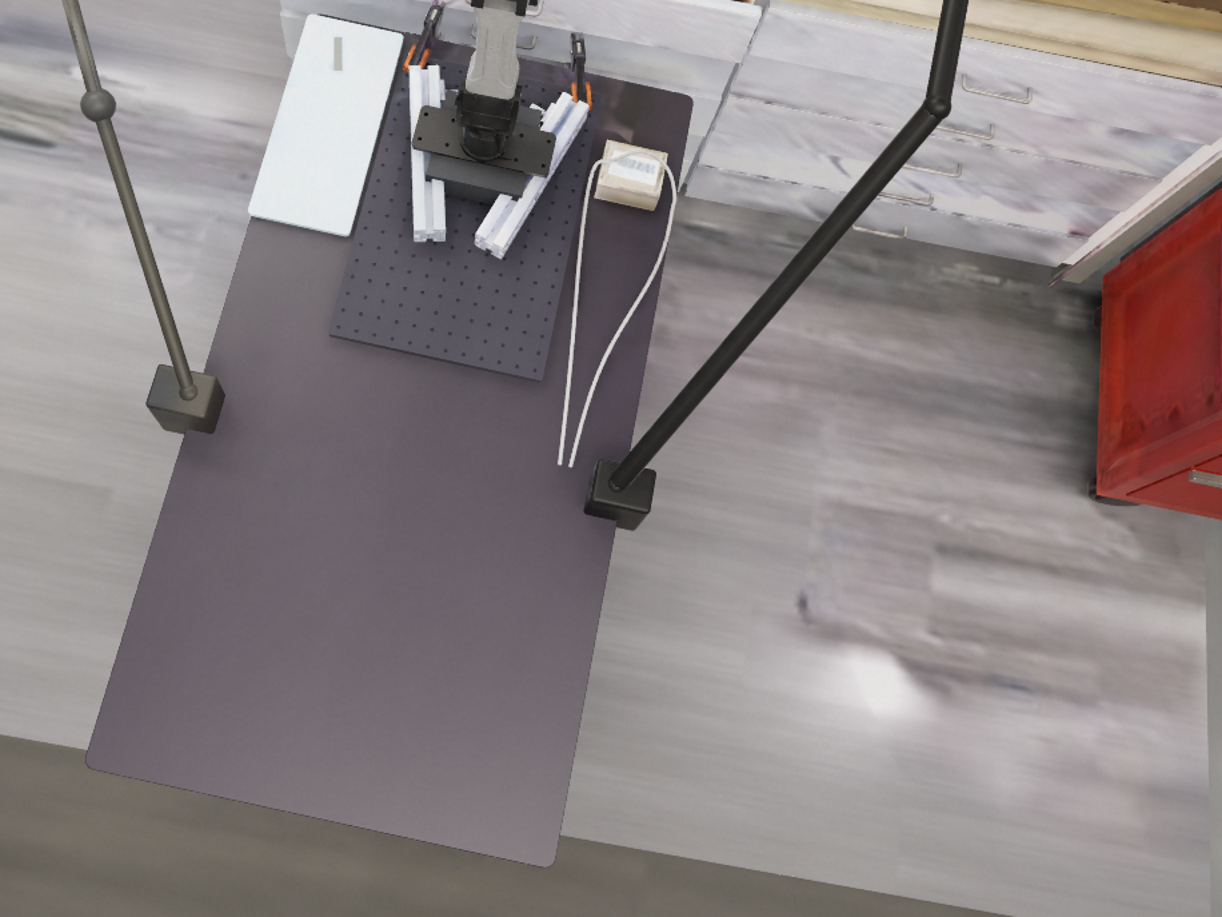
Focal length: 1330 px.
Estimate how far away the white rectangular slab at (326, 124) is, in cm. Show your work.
Physical span: about 15.1 cm
Edge pixels: (277, 111), (376, 138)
Apparent span = sqrt((376 - 277)^2 + (138 - 111)^2) = 103 px
Distance from the camera = focal length * physical span / apparent span = 1330 * 15.1 / 103 = 195.0 cm
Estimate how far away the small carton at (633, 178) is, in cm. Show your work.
Physical span: about 9.2 cm
Edge pixels: (599, 171), (661, 185)
Apparent span = sqrt((661 - 599)^2 + (185 - 171)^2) = 64 px
Distance from the camera = focal length * physical span / apparent span = 1330 * 9.2 / 64 = 191.2 cm
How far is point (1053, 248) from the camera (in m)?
2.590
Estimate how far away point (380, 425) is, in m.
1.823
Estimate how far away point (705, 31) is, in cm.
206.5
